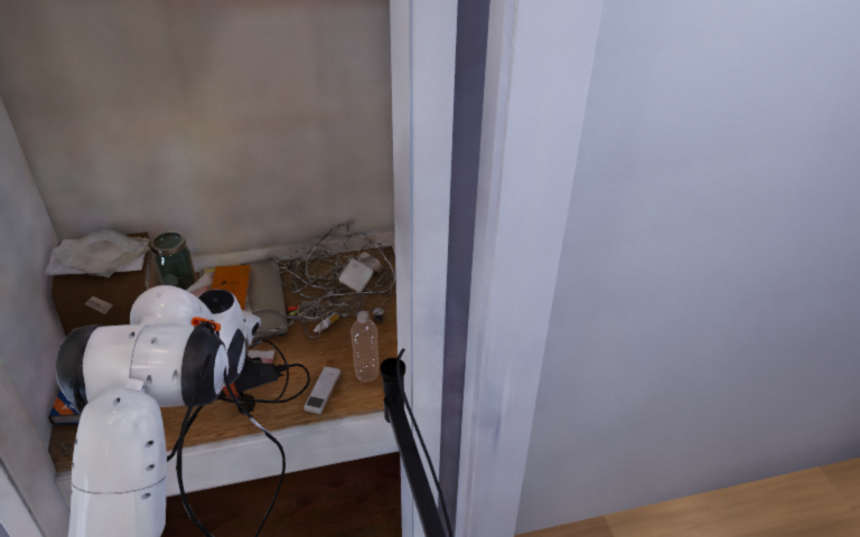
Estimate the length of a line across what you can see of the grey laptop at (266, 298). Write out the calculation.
True size ≈ 8.6 cm
Opposite edges: (250, 301), (283, 296)
Size in pixels = √((283 − 250)² + (301 − 296)²) = 33 px
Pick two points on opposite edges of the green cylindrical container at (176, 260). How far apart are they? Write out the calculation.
True size ≈ 9.1 cm
Opposite edges: (155, 265), (191, 257)
Size in pixels = √((191 − 155)² + (265 − 257)²) = 37 px
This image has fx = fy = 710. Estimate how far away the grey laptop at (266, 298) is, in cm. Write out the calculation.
Distance from the camera = focal length × true size ÷ size in pixels = 710 × 8.6 ÷ 33 = 185.0 cm
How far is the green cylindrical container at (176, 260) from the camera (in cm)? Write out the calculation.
Distance from the camera = focal length × true size ÷ size in pixels = 710 × 9.1 ÷ 37 = 174.6 cm
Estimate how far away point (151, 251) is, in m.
1.890
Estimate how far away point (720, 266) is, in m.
1.655
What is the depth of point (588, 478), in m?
2.109
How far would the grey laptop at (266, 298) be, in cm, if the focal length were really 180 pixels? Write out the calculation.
Distance from the camera = focal length × true size ÷ size in pixels = 180 × 8.6 ÷ 33 = 46.9 cm
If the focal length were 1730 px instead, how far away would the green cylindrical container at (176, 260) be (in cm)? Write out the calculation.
Distance from the camera = focal length × true size ÷ size in pixels = 1730 × 9.1 ÷ 37 = 425.5 cm
